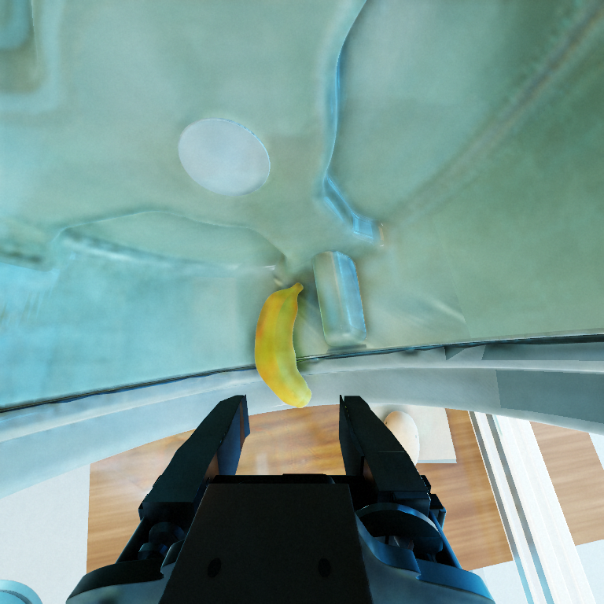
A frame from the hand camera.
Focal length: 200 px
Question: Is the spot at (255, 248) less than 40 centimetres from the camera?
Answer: Yes.

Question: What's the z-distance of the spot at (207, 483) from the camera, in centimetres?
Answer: ~6.7 centimetres.

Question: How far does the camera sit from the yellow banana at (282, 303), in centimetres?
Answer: ~14.4 centimetres.

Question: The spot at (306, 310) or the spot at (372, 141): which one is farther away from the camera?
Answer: The spot at (306, 310).

